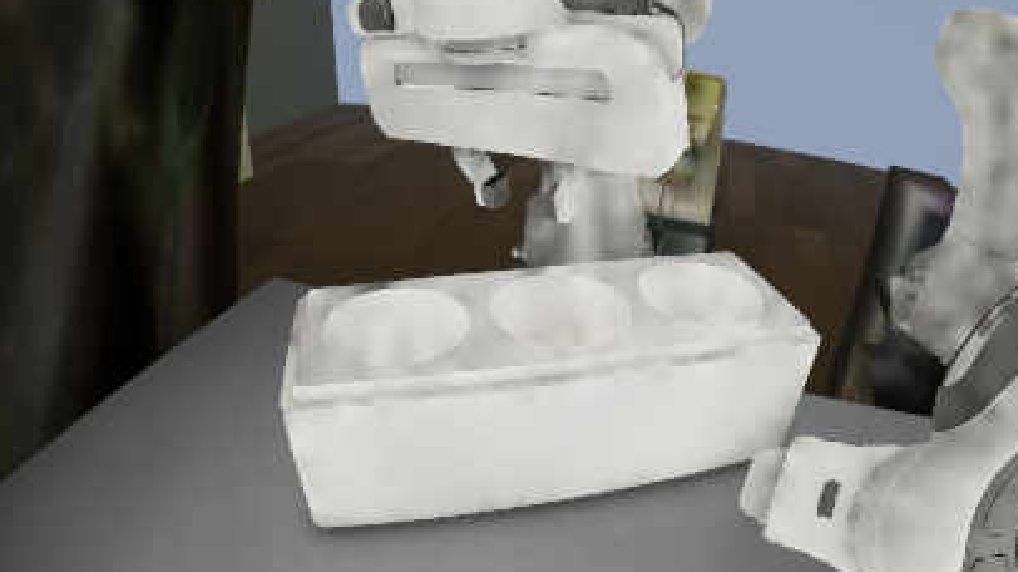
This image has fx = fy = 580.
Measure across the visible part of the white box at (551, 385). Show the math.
Physical size ~ 18.2 cm
Edges: (540, 269), (562, 498)
Size in pixels = sqrt((562 - 540)**2 + (498 - 269)**2) = 230 px
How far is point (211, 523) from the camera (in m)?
0.398
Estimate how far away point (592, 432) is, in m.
0.384
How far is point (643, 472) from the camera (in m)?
0.415
